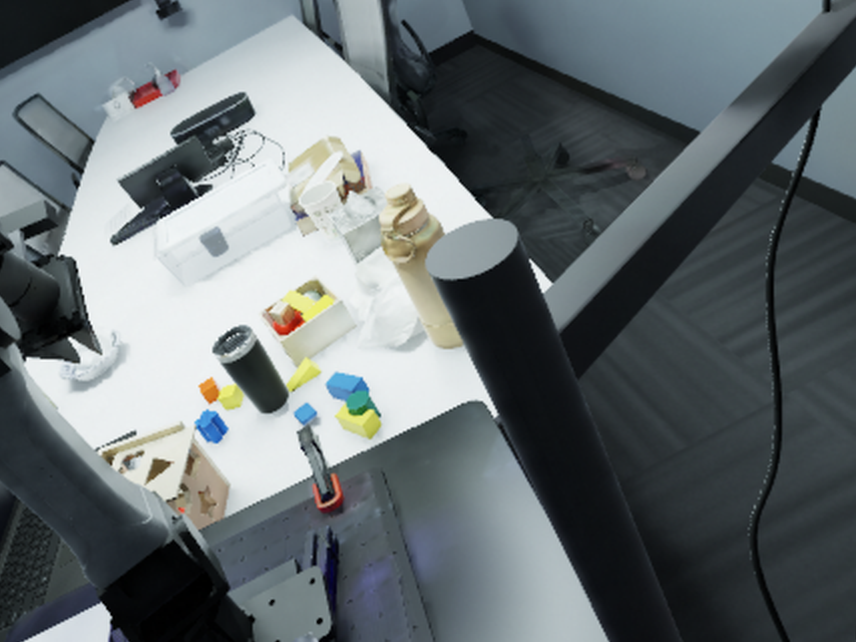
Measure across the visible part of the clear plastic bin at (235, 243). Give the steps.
Physical size ≈ 31.7 cm
Edge pixels: (158, 260), (290, 223)
Size in the image = √((290 − 158)² + (260 − 223)²) = 137 px
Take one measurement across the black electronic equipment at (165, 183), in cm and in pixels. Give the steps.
Physical size ≈ 25.8 cm
Edge pixels: (134, 202), (210, 158)
Size in the image = √((210 − 134)² + (202 − 158)²) = 88 px
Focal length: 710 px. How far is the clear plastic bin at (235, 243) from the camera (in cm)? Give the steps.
Depth = focal length × physical size ÷ size in the image = 710 × 31.7 ÷ 137 = 164.3 cm
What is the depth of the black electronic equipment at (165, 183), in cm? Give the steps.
Depth = focal length × physical size ÷ size in the image = 710 × 25.8 ÷ 88 = 208.2 cm
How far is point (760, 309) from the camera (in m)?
1.809
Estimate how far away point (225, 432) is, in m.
1.175
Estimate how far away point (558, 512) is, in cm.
28.8
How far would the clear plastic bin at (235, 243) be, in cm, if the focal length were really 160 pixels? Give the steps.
Depth = focal length × physical size ÷ size in the image = 160 × 31.7 ÷ 137 = 37.0 cm
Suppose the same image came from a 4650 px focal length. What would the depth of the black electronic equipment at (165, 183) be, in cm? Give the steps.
Depth = focal length × physical size ÷ size in the image = 4650 × 25.8 ÷ 88 = 1363.3 cm
